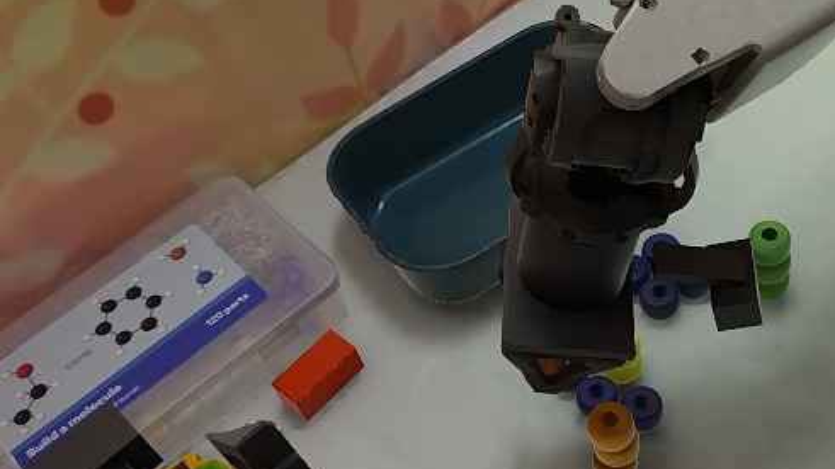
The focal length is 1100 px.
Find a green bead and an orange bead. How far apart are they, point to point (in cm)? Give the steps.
Green bead: pixel (771, 252), depth ~ 71.1 cm
Orange bead: pixel (607, 423), depth ~ 67.0 cm
Difference in the image plane ~ 15.3 cm
Depth difference = 71.1 - 67.0 = 4.1 cm
Straight-line distance = sqrt(difference in the image plane**2 + depth difference**2) = sqrt(15.3**2 + 4.1**2) = 15.8 cm
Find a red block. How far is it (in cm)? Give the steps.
Location: (306, 393)
Edge pixels: (286, 405), (350, 344)
Span in the image = sqrt((350 - 286)**2 + (405 - 344)**2) = 88 px
True span ~ 6.0 cm
Distance = focal length * true span / span in the image = 1100 * 6.0 / 88 = 75.0 cm
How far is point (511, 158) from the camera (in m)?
0.488
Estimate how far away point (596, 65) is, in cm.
44.5
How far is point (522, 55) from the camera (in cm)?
85.5
